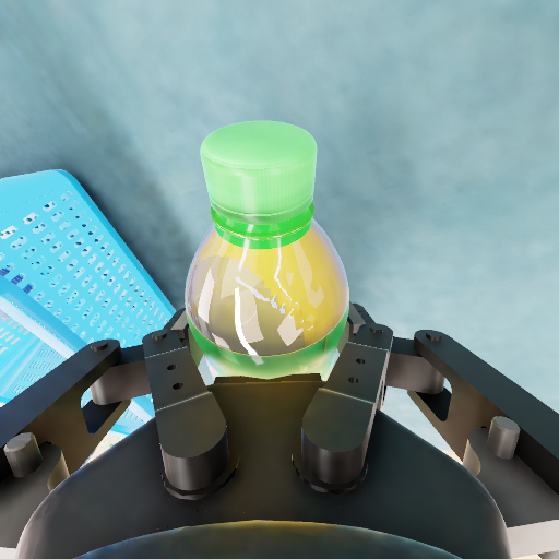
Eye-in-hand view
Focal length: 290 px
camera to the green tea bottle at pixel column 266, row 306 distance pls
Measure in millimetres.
85 mm
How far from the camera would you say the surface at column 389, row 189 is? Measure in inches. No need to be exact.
6 in
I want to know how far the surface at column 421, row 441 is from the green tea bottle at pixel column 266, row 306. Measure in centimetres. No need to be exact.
5 cm
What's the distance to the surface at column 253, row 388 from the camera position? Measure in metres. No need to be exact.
0.08 m
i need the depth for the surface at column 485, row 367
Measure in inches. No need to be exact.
3 in
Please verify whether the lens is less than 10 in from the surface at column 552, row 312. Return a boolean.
True
